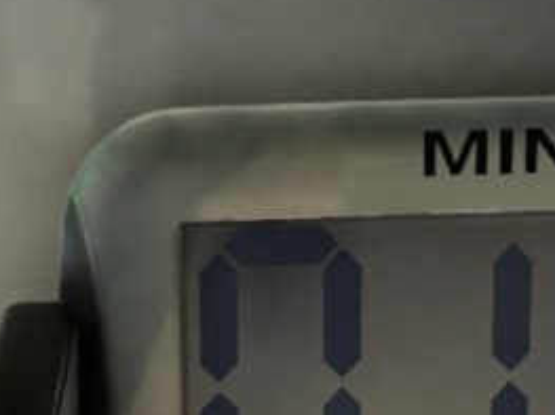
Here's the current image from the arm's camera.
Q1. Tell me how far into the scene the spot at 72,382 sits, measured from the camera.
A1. ~14.5 cm

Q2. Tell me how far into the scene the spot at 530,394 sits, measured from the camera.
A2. ~15.7 cm

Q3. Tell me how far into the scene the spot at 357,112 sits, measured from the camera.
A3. ~15.2 cm

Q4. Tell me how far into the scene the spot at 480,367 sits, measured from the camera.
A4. ~15.6 cm

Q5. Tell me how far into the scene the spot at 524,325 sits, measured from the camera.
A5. ~15.6 cm

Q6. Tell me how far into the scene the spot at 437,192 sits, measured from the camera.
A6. ~15.1 cm

